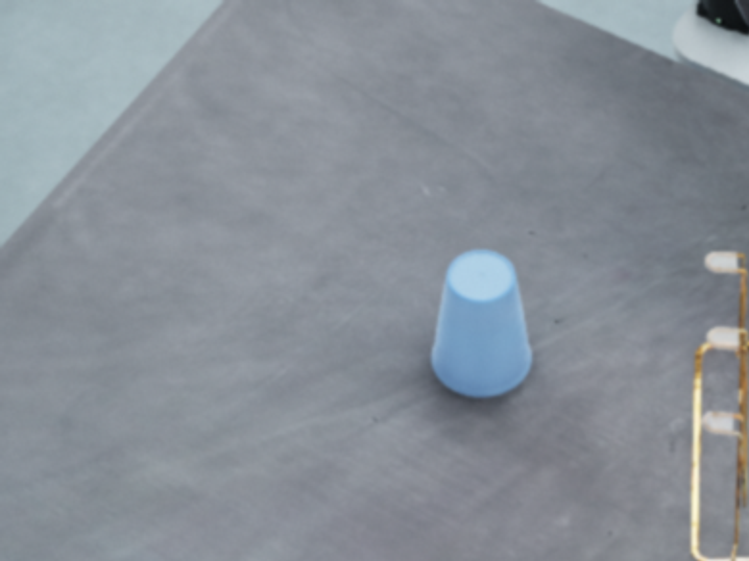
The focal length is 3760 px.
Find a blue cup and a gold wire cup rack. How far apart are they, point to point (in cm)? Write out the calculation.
Blue cup: pixel (486, 298), depth ≈ 304.5 cm
Gold wire cup rack: pixel (732, 339), depth ≈ 297.2 cm
Gap across the image ≈ 19.7 cm
Depth gap = 304.5 - 297.2 = 7.3 cm
Distance = √(gap across the image² + depth gap²) = √(19.7² + 7.3²) = 21.0 cm
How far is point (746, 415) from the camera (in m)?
3.022
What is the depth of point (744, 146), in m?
3.292
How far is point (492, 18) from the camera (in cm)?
339.0
